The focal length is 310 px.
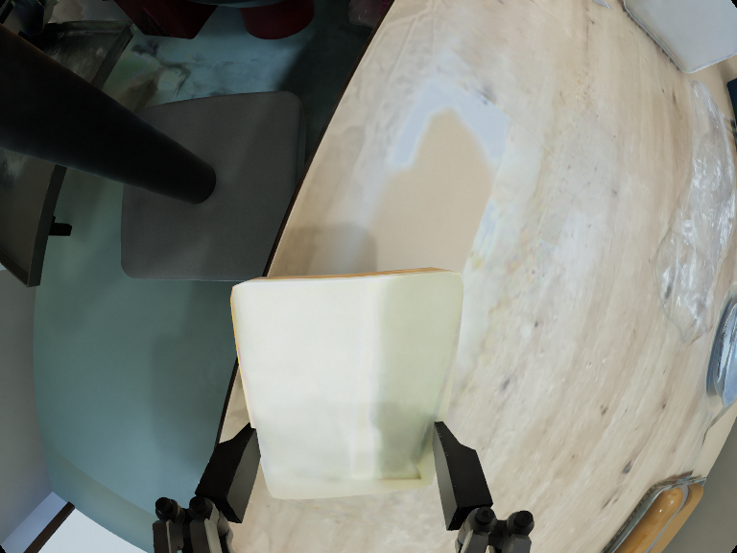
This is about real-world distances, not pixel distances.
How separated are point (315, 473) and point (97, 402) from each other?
5.462ft

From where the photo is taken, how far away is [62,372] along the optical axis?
1000 millimetres

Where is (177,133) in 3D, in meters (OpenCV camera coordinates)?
(-0.579, -0.431, 0.761)

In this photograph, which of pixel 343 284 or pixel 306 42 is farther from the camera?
pixel 306 42

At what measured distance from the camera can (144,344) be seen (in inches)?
41.20

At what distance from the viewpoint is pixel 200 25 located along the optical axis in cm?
92.2

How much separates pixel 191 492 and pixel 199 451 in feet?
1.034

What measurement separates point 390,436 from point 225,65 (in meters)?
1.389

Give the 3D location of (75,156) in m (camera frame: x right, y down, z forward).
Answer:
(-0.412, -0.169, 0.281)

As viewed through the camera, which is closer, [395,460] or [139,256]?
[395,460]

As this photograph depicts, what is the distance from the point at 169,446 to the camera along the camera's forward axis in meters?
1.092

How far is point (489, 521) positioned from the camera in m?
0.071

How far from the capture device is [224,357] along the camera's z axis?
1088mm

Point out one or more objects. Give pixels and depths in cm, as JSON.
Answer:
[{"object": "pale cream slice", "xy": [369, 424], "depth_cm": 12.6}, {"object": "crumpled clear plastic sheet", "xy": [681, 279], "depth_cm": 24.2}]

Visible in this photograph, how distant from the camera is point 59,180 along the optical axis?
0.418m

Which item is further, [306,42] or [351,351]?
[306,42]

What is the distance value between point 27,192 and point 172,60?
90.8cm

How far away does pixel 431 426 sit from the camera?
129mm
